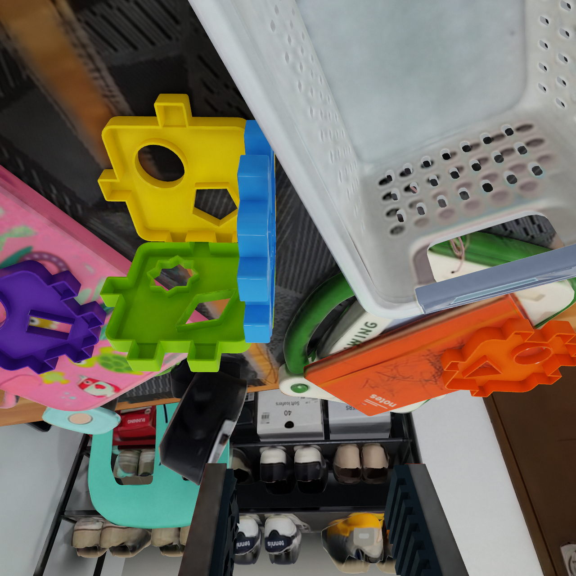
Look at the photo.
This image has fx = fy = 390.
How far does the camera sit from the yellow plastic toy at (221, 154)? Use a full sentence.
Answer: The image puts the yellow plastic toy at (221, 154) at a depth of 26.1 cm.
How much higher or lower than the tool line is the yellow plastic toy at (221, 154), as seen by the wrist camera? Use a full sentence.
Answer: Seen from the wrist camera, the yellow plastic toy at (221, 154) sits off the gripper axis vertically, at 6.2 cm up.
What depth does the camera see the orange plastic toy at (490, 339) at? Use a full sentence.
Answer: The camera is separated from the orange plastic toy at (490, 339) by 33.2 cm.
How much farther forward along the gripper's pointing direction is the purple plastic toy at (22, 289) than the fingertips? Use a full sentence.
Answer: The approach-axis offset between the TCP and the purple plastic toy at (22, 289) is 20.3 cm.
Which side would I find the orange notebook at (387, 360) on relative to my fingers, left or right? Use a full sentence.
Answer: To grasp the orange notebook at (387, 360), the jaws have to slide right.
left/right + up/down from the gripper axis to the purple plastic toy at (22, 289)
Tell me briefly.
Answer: It's 22.2 cm left and 4.2 cm down.
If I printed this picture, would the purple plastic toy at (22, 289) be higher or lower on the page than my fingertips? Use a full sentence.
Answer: The purple plastic toy at (22, 289) is higher in the picture.
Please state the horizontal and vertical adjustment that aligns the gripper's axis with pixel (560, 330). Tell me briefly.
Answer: Move the gripper 22.3 cm right and 8.0 cm down.
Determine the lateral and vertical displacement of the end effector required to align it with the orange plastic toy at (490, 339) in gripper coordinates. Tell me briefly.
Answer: Shift 16.7 cm right and 9.0 cm down.
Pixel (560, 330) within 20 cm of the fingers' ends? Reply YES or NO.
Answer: NO
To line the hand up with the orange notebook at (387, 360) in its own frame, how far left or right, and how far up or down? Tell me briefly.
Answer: You'd move 9.1 cm right and 14.0 cm down.
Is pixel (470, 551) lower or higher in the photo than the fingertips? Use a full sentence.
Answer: In the photo, pixel (470, 551) appears lower than the fingertips.
